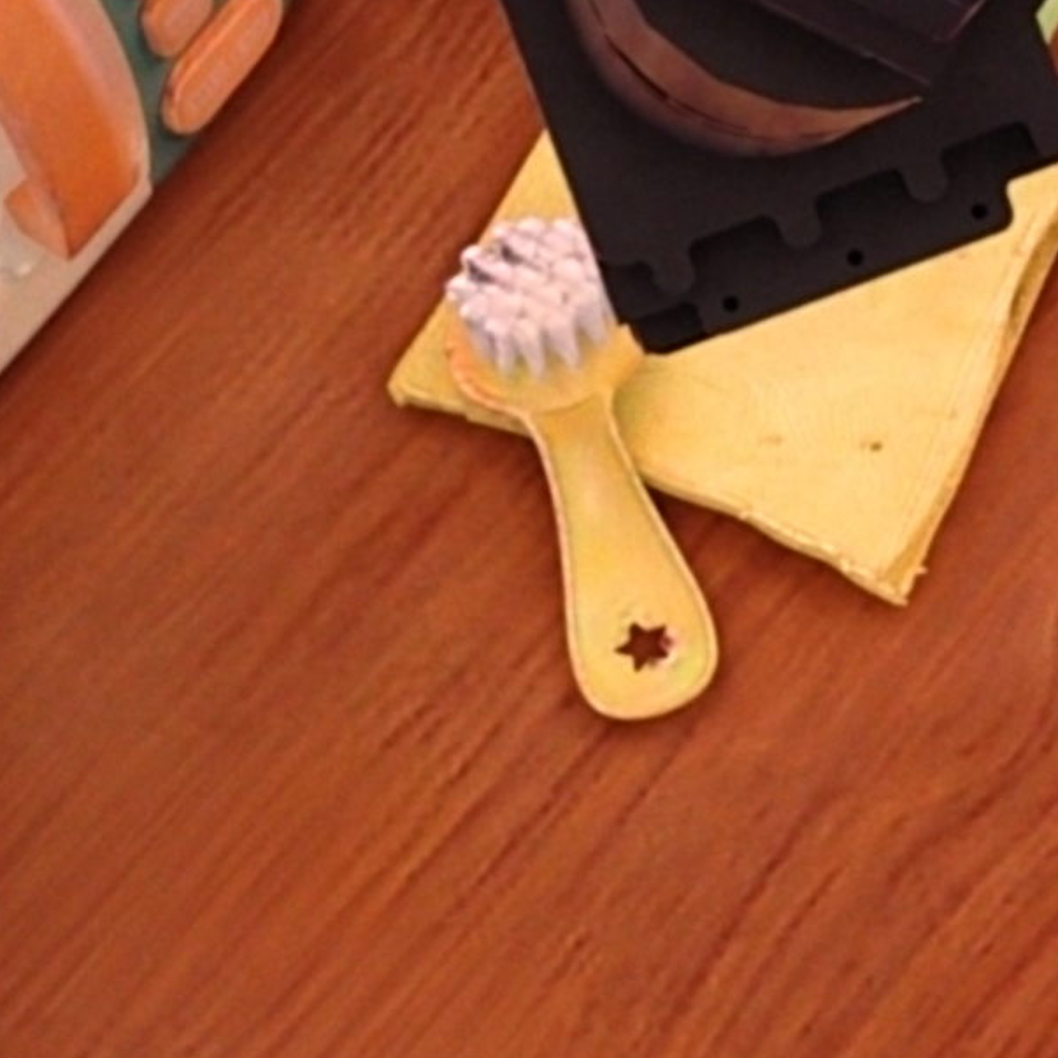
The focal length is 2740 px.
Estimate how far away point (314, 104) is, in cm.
58.3
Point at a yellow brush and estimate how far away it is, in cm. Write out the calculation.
Position in the image: (518, 309)
Edges: (493, 233), (685, 702)
Apparent size = √((685 − 493)² + (702 − 233)²) = 507 px
Actual size ≈ 9.7 cm
Depth = focal length × actual size ÷ apparent size = 2740 × 9.7 ÷ 507 = 52.4 cm
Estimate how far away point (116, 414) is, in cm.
55.5
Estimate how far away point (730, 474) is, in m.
0.528
